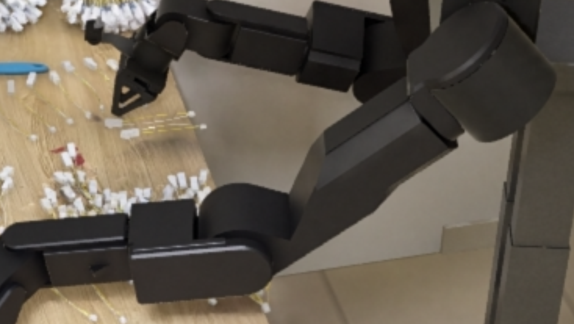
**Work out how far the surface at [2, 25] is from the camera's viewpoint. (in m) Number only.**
2.84

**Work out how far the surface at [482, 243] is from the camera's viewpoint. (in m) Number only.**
3.69

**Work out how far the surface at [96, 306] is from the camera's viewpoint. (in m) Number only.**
2.32

